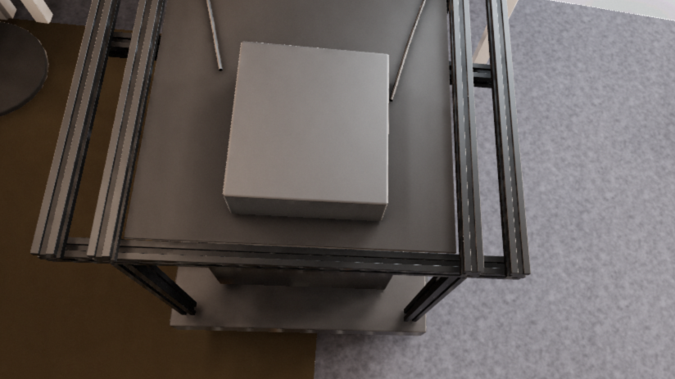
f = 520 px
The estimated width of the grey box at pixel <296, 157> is 22.9cm.
